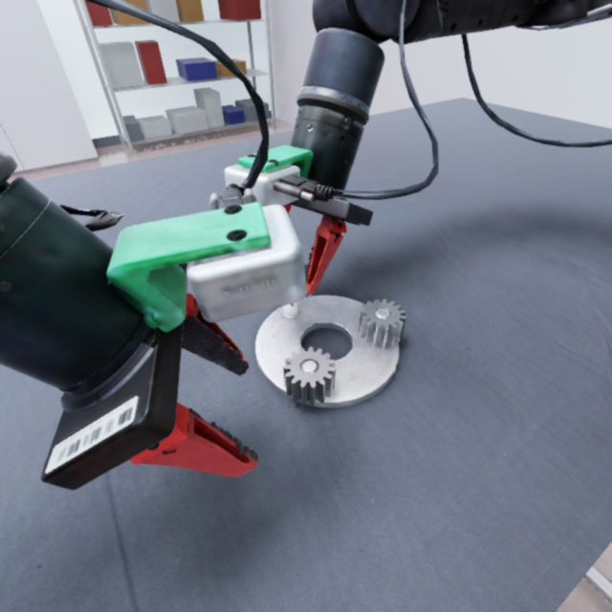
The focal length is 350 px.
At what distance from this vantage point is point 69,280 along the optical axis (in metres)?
0.113

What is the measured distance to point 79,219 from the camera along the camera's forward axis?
0.546 meters

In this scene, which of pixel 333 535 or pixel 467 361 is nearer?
pixel 333 535

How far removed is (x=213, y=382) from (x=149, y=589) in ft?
0.478

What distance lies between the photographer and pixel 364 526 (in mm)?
225

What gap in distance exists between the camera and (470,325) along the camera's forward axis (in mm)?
360

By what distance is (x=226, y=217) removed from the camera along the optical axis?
0.132m

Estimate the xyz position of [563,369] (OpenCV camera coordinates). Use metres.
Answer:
(0.234, 0.058, 0.316)

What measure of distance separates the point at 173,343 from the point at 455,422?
0.770ft

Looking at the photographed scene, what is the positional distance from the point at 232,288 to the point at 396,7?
264 millimetres

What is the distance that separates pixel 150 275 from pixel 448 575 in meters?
0.234

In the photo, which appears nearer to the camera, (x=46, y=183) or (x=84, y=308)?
(x=84, y=308)

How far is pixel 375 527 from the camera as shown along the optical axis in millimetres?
224

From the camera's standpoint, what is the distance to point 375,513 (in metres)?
0.230

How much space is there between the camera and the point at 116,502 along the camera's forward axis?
23.7cm

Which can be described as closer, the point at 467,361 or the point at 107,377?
the point at 107,377

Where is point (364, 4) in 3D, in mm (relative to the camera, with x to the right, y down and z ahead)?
(41, -212, 244)
